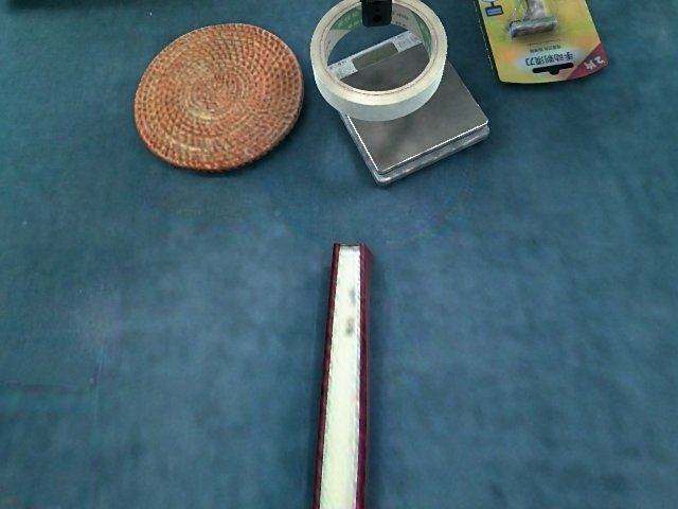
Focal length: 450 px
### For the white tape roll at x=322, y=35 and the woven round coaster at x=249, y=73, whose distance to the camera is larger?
the woven round coaster

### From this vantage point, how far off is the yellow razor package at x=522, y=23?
roughly 389 mm

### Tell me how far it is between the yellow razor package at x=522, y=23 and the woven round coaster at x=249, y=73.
roughly 247 mm

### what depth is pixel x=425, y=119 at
roughly 370 mm

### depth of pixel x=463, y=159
roughly 379 mm

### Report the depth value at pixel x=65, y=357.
roughly 357 mm

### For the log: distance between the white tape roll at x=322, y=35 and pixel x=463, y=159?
roughly 152 mm

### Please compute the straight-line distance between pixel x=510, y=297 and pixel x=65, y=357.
roughly 354 mm

